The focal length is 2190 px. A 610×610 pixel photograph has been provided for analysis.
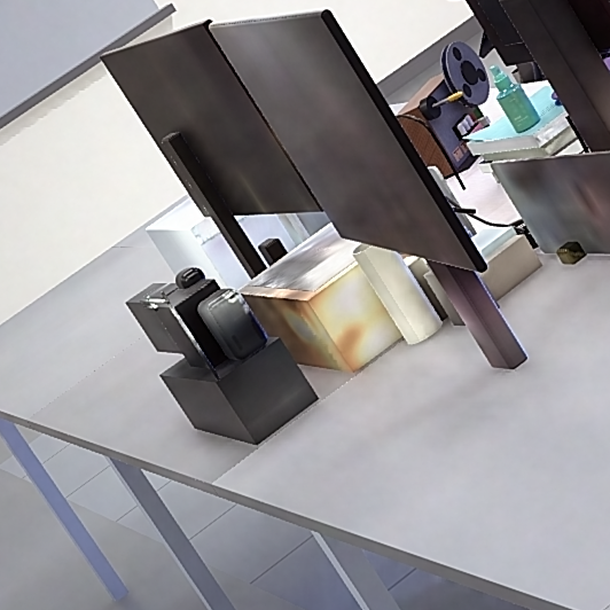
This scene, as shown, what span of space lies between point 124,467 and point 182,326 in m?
1.232

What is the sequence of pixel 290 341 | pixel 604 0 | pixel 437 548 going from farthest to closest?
pixel 290 341 > pixel 604 0 > pixel 437 548

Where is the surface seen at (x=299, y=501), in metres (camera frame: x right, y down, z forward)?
(-0.007, 0.260, 2.889)

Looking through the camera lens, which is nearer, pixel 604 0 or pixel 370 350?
pixel 604 0

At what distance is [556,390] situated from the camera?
2.703 meters

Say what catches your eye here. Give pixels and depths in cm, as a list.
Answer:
- white cylindrical container [415, 314]: 322.1 cm
- teal spray bottle [518, 115]: 359.8 cm

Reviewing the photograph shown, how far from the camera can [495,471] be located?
257.1 centimetres

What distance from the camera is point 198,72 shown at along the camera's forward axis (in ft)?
11.091

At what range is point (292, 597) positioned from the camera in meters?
4.885

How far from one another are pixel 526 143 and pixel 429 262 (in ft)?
2.542

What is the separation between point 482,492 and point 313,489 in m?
0.416

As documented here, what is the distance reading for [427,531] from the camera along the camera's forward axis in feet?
8.285

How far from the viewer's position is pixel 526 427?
2.647 meters

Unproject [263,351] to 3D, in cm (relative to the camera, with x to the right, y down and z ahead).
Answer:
(-6.2, 6.9, 323.7)

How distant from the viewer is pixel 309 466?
300.4 centimetres

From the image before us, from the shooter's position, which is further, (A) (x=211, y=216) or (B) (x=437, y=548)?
(A) (x=211, y=216)

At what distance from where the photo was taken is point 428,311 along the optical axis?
3.230m

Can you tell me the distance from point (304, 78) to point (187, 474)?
0.777 meters
